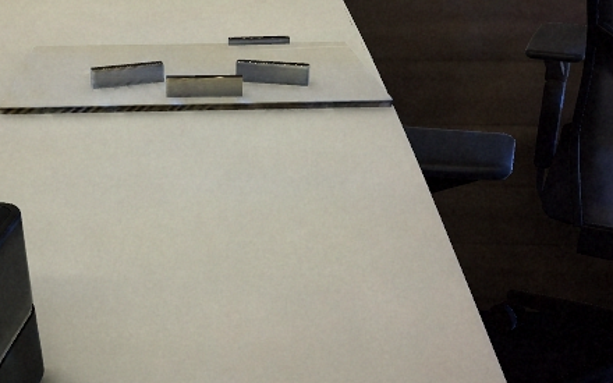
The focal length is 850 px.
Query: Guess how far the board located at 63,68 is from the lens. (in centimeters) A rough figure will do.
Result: 72 centimetres
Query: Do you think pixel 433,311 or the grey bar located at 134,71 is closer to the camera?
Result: Pixel 433,311
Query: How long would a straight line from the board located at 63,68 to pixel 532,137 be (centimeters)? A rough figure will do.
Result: 119 centimetres
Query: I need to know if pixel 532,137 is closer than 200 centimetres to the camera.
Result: Yes
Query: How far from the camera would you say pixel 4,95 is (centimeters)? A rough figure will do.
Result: 66 centimetres
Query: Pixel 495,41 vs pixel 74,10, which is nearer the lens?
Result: Pixel 74,10
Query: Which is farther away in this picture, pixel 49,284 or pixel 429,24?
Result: Pixel 429,24
